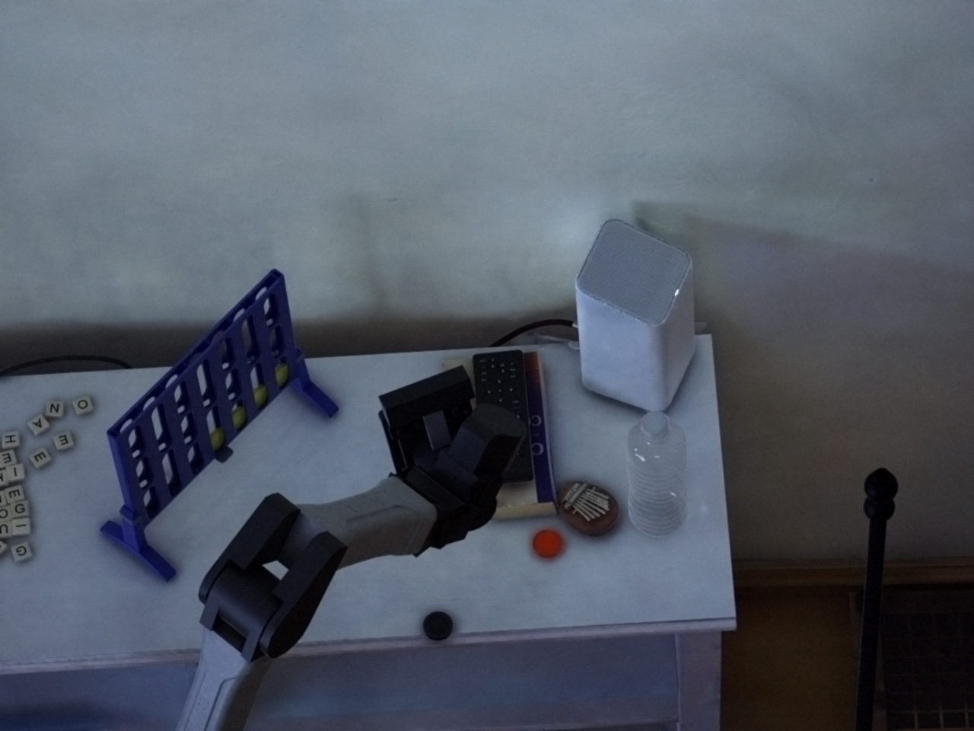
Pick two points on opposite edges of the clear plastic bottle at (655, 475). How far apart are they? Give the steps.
True size: about 6.2 cm
Endpoints: (627, 476), (687, 475)
Apparent size = sqrt((687 - 627)^2 + (476 - 475)^2) = 60 px
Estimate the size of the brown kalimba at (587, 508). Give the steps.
True size: about 7.2 cm
Endpoints: (558, 492), (616, 524)
Apparent size = sqrt((616 - 558)^2 + (524 - 492)^2) = 66 px
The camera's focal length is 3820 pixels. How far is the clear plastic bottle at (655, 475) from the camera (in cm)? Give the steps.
Distance from the camera = focal length * true size / apparent size = 3820 * 6.2 / 60 = 394.7 cm
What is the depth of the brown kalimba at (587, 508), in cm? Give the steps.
Distance from the camera = focal length * true size / apparent size = 3820 * 7.2 / 66 = 416.7 cm
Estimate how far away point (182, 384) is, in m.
4.00
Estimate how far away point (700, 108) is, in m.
3.94
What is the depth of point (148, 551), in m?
4.11
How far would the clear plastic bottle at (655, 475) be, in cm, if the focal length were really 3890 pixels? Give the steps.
Distance from the camera = focal length * true size / apparent size = 3890 * 6.2 / 60 = 402.0 cm
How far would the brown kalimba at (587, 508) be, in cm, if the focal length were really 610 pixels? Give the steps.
Distance from the camera = focal length * true size / apparent size = 610 * 7.2 / 66 = 66.5 cm
